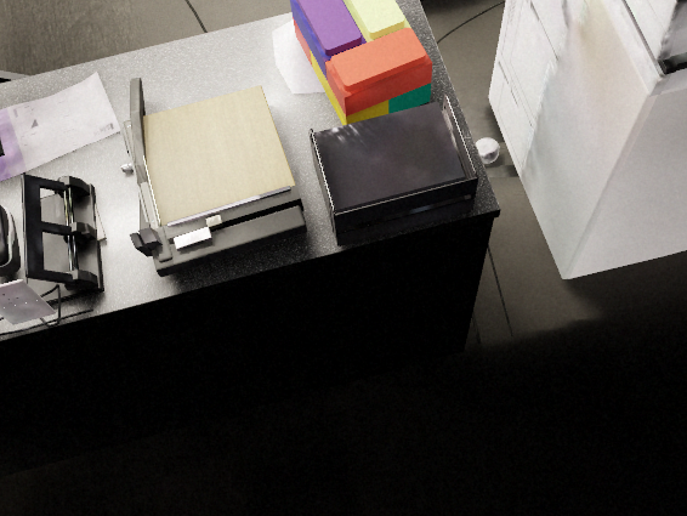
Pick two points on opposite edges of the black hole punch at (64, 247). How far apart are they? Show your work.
Real size: about 25.3 cm
Edges: (62, 176), (67, 300)
Size in the image = sqrt((67 - 62)^2 + (300 - 176)^2) = 124 px
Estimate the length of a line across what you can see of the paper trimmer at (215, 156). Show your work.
Real size: about 30.0 cm
Edges: (135, 181), (278, 137)
Size in the image = sqrt((278 - 135)^2 + (181 - 137)^2) = 150 px
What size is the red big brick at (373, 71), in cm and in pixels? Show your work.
Real size: about 20.2 cm
Edges: (331, 89), (425, 51)
Size in the image = sqrt((425 - 331)^2 + (89 - 51)^2) = 101 px
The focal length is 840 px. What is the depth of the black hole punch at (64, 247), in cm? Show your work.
Depth = focal length * real size / size in the image = 840 * 25.3 / 124 = 171.4 cm
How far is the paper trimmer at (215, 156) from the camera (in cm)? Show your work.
Depth = focal length * real size / size in the image = 840 * 30.0 / 150 = 168.0 cm
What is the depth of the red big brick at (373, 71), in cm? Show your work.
Depth = focal length * real size / size in the image = 840 * 20.2 / 101 = 168.0 cm
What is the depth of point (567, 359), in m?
2.44
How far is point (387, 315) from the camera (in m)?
2.04
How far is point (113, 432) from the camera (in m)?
2.30
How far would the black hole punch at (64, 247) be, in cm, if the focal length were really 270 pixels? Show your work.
Depth = focal length * real size / size in the image = 270 * 25.3 / 124 = 55.1 cm
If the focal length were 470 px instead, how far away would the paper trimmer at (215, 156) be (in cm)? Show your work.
Depth = focal length * real size / size in the image = 470 * 30.0 / 150 = 94.0 cm
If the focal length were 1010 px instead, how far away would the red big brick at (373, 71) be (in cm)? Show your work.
Depth = focal length * real size / size in the image = 1010 * 20.2 / 101 = 202.0 cm
